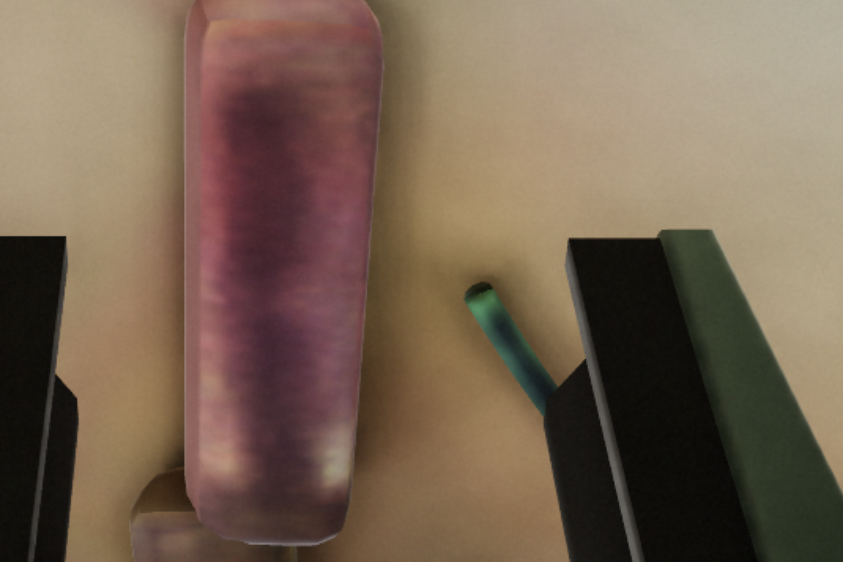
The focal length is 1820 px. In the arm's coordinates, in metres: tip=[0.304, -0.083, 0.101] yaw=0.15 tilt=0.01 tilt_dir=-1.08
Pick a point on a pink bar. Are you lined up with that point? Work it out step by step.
Pink bar: pixel (284, 144)
Going straight down, the gripper lands at: (305, 178)
Error right in the picture ≈ -0.001 m
Error up in the picture ≈ 0.004 m
Picture right, in the arm's axes = (cos(yaw), sin(yaw)) = (cos(0.15), sin(0.15)) = (0.989, 0.149)
Picture up, in the arm's axes = (-sin(yaw), cos(yaw)) = (-0.149, 0.989)
Move = error right × picture right + error up × picture up = -0.001 × (0.989, 0.149) + 0.004 × (-0.149, 0.989) = (-0.002, 0.004) m
Target = tip + move = (0.304, -0.083) + (-0.002, 0.004) = (0.302, -0.079) m
Distance to move = √((-0.002)² + 0.004²) = 0.004 m
Lined up (within 0.02 m)? 0.004 < 0.02, so yes
